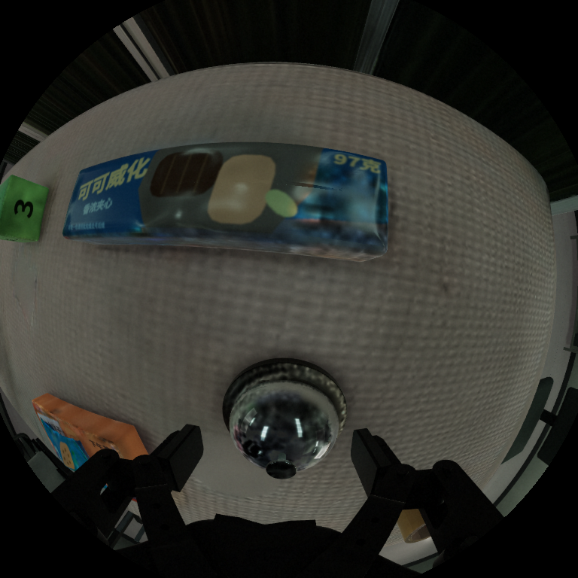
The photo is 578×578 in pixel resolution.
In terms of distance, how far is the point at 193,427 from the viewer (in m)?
0.092

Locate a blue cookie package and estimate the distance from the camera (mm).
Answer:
[136,208], 90 mm

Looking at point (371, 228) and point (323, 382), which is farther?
point (323, 382)

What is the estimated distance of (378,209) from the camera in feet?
0.291

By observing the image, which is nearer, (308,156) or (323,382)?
(308,156)

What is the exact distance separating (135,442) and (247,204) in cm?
21.9

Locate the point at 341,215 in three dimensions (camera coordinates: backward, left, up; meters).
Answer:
(-0.089, -0.023, 0.032)

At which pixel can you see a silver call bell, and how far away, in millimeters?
(272, 394), 105 millimeters

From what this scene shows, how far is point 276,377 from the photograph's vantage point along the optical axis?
0.120 meters

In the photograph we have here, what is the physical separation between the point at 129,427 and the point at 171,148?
224 millimetres

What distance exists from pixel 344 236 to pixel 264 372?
8.8cm

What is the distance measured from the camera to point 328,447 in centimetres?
9.8

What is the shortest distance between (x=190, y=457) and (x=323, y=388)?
0.087m

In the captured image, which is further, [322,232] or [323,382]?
[323,382]

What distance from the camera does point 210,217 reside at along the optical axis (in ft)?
0.294

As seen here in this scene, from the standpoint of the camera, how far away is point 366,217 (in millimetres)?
89

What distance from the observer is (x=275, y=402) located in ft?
0.331

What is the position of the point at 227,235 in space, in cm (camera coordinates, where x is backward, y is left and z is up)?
(-9.4, 2.8, 2.4)

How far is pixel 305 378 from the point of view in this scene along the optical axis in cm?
12.1
